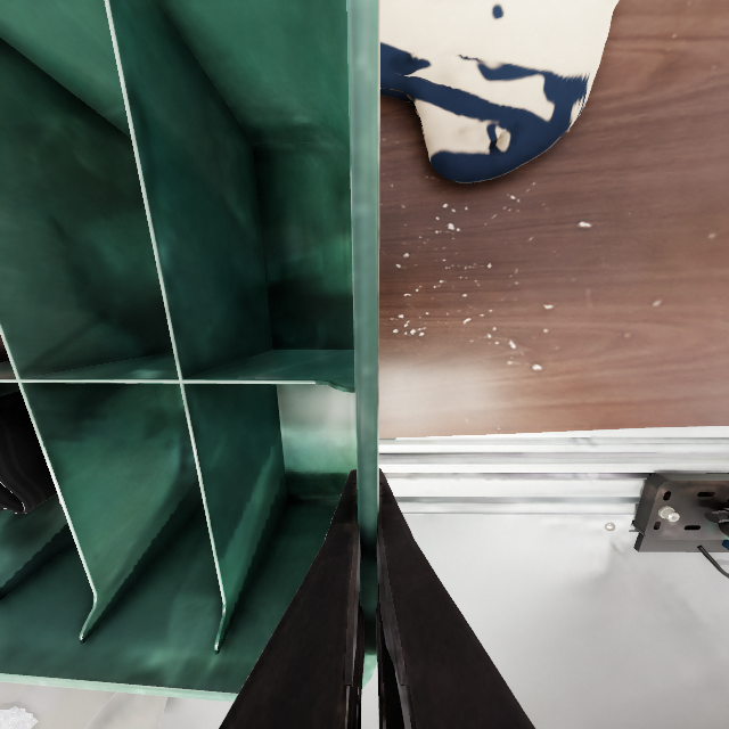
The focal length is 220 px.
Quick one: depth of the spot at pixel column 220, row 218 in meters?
0.091 metres.
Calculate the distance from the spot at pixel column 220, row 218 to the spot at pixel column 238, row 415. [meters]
0.084 metres.
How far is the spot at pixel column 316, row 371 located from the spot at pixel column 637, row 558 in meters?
0.419 metres.
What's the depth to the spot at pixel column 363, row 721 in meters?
0.324 metres.
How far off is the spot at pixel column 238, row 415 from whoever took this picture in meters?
0.103 metres.
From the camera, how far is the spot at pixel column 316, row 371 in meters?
0.081 metres.
